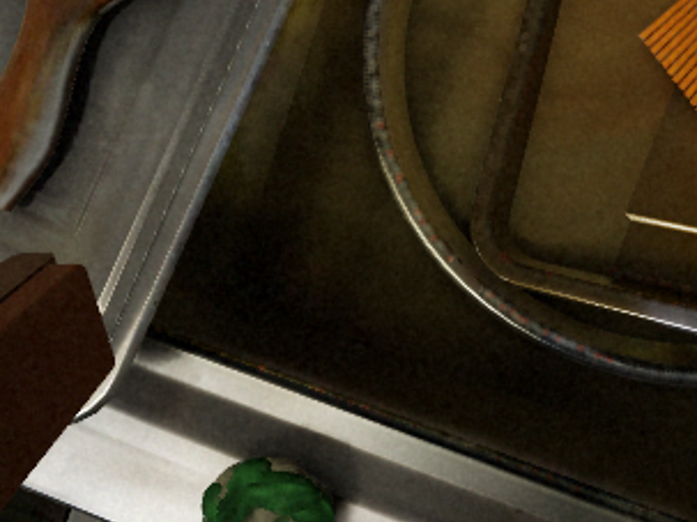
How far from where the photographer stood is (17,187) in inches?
11.41

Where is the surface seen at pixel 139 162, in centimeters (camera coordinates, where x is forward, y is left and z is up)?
(28.6, 8.2, 4.1)

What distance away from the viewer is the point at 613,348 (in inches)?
12.59

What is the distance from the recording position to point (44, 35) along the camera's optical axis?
0.935 ft

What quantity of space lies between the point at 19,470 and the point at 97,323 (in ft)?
0.051

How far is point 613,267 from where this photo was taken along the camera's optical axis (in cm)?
33.8

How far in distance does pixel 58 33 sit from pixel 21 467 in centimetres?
26.3

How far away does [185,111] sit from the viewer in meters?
0.281

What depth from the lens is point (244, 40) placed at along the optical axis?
239 mm

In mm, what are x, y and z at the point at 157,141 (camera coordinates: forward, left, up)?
(284, 74, 49)

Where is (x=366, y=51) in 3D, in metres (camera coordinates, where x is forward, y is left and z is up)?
(0.352, -0.012, 0.113)

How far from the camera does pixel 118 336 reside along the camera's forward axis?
250 millimetres

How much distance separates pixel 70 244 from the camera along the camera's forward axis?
0.965 feet

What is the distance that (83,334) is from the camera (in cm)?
6.8
